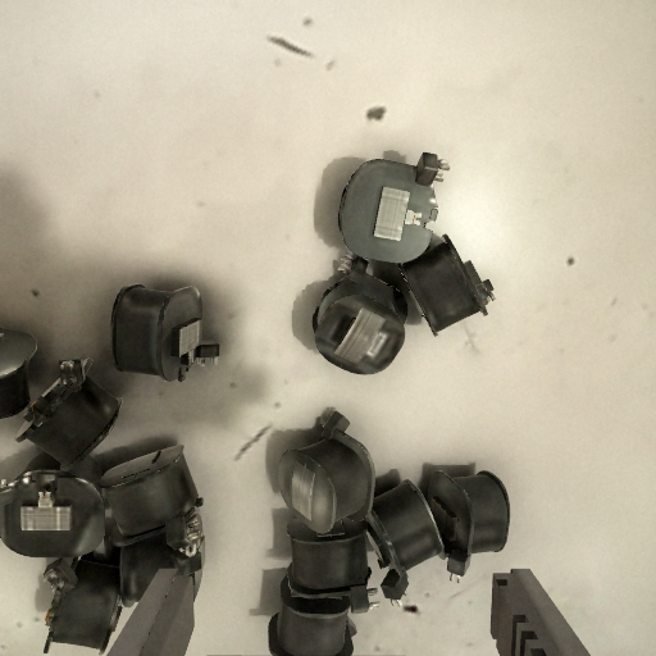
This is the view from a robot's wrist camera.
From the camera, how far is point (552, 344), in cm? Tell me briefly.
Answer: 23.8 centimetres, roughly.
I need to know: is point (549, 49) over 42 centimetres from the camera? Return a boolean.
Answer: False
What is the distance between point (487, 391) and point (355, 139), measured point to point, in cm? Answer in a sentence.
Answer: It's about 11.3 centimetres.
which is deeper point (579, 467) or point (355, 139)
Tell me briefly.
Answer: Point (579, 467), I'd say.
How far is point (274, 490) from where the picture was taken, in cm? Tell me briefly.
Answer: Roughly 23.7 centimetres from the viewpoint.
